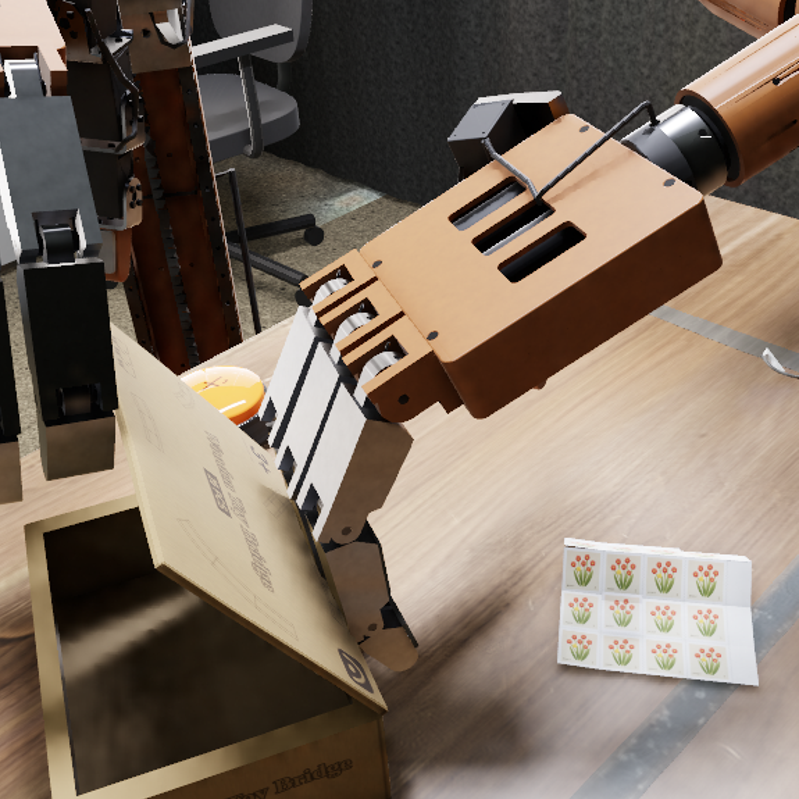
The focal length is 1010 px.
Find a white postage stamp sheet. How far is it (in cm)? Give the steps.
Location: (706, 607)
Edges: (561, 601), (751, 620)
Apparent size = √((751 - 561)² + (620 - 601)²) = 191 px
True size ≈ 10.1 cm
Distance from the camera = focal length · true size / apparent size = 1010 · 10.1 / 191 = 53.4 cm
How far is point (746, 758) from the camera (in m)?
0.485
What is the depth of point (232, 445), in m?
0.543
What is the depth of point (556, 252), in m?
0.447
